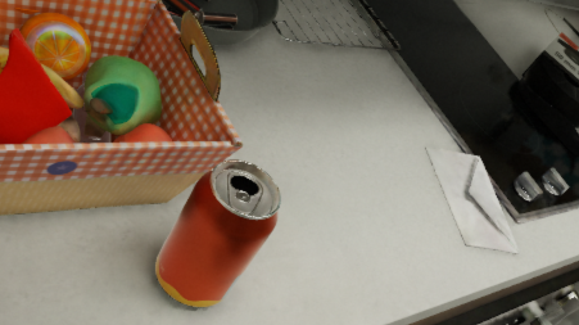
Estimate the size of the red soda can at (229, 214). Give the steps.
Physical size ≈ 12.6 cm
Opposite edges: (182, 304), (256, 165)
Apparent size = √((256 − 182)² + (304 − 165)²) = 157 px
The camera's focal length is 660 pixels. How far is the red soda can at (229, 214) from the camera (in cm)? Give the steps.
Depth = focal length × physical size ÷ apparent size = 660 × 12.6 ÷ 157 = 53.0 cm
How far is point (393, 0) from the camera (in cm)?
109.3
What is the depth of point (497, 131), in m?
1.001
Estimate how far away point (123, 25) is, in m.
0.588
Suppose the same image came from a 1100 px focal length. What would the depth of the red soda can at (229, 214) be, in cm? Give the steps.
Depth = focal length × physical size ÷ apparent size = 1100 × 12.6 ÷ 157 = 88.3 cm
